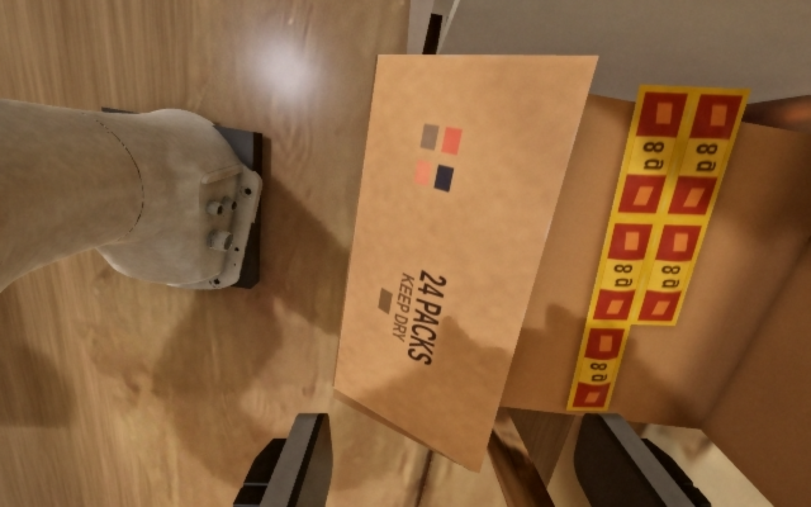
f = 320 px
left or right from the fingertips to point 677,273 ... right
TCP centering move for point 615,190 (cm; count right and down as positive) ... 15.1, -3.7
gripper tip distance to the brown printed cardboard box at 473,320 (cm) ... 12.4
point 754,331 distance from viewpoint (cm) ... 28.8
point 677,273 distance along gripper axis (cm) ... 17.8
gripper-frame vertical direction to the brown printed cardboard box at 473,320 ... down
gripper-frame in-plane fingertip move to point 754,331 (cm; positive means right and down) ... 30.5, 8.9
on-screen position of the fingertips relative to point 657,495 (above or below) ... above
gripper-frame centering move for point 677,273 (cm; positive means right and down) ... 21.0, 2.8
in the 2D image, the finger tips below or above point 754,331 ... below
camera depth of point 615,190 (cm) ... 24.8
